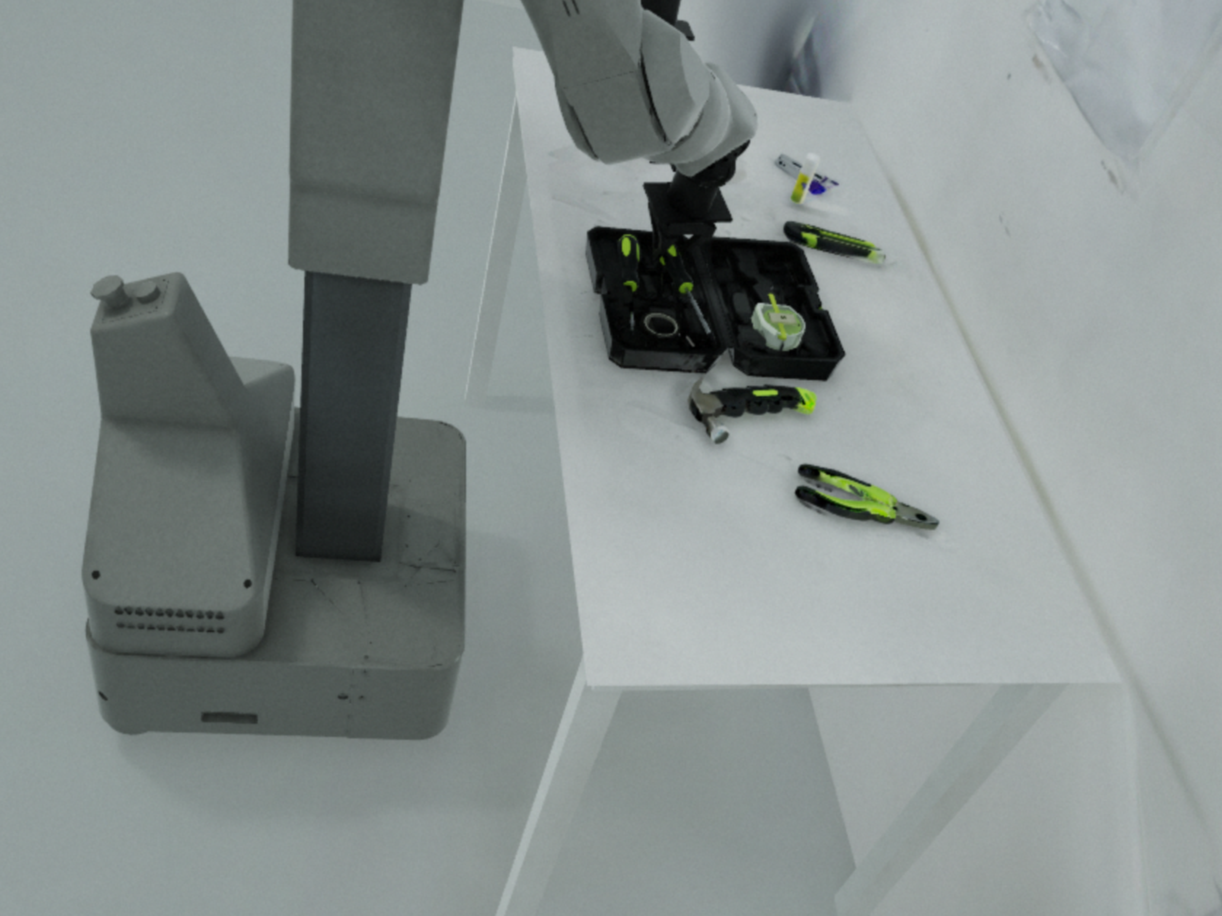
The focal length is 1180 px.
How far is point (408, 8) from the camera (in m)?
1.11
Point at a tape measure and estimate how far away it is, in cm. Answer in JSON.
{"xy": [775, 318], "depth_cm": 150.2}
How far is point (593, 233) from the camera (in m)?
1.55
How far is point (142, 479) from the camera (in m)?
1.51
